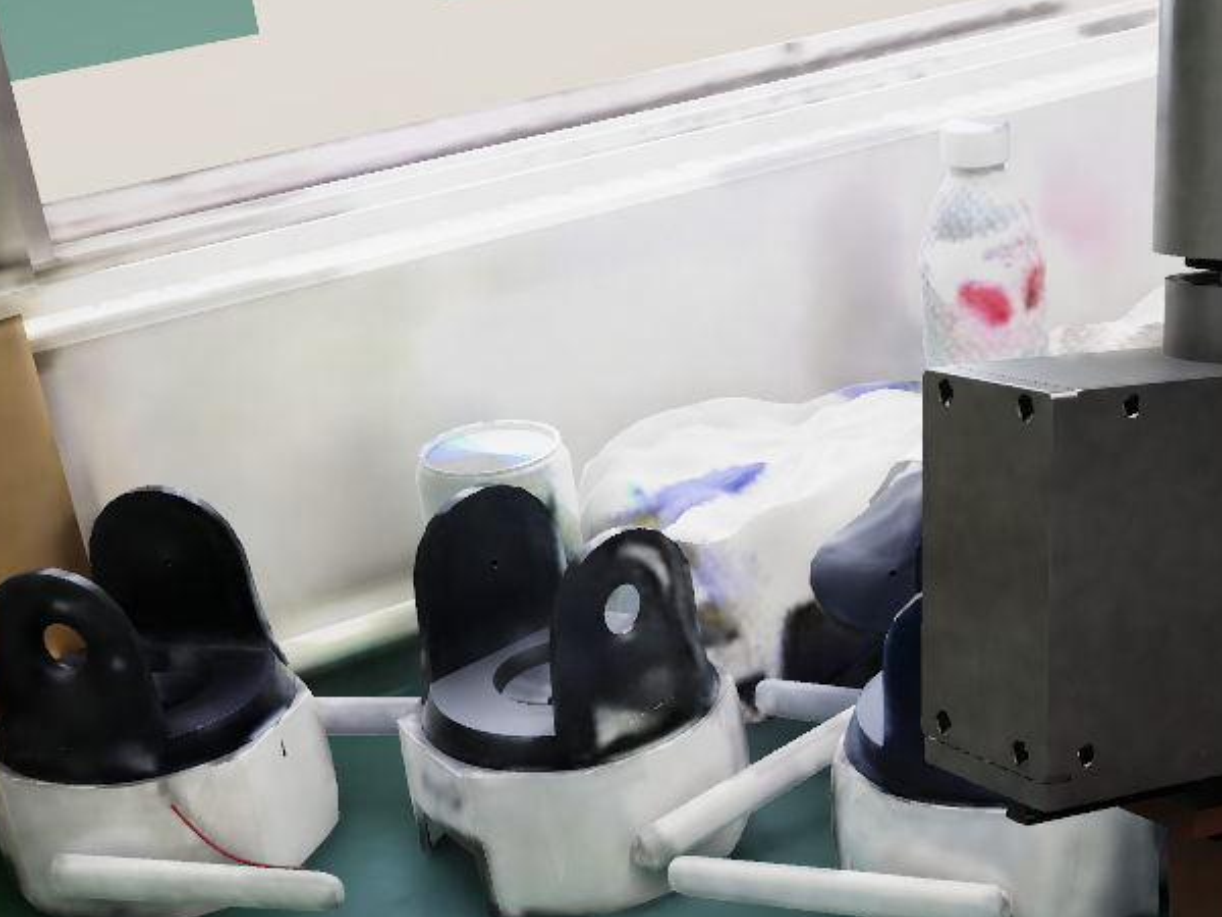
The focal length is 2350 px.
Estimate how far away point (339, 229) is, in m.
1.02
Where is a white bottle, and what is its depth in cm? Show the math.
Pixel: (990, 318)
Edges: (920, 243), (1042, 236)
Size in the image = sqrt((1042 - 920)^2 + (243 - 236)^2) = 122 px
Actual size ≈ 5.6 cm
Depth = focal length * actual size / size in the image = 2350 * 5.6 / 122 = 107.9 cm
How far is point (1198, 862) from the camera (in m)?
0.52
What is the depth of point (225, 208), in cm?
103.4
